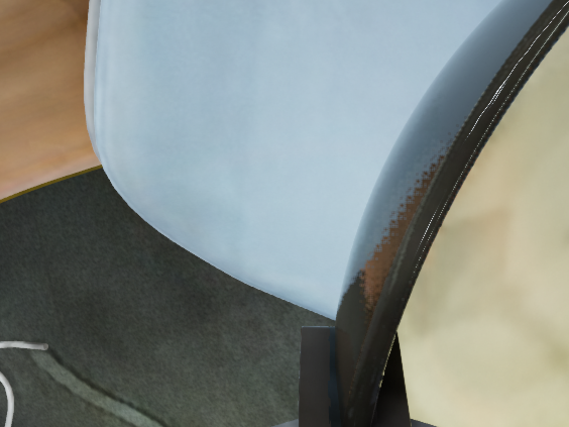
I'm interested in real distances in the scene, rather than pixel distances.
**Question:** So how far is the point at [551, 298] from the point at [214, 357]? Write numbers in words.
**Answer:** one thousand one hundred fifty-nine millimetres

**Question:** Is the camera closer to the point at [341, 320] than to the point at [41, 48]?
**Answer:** yes

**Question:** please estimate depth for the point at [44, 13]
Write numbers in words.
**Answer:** seven hundred fifty-five millimetres

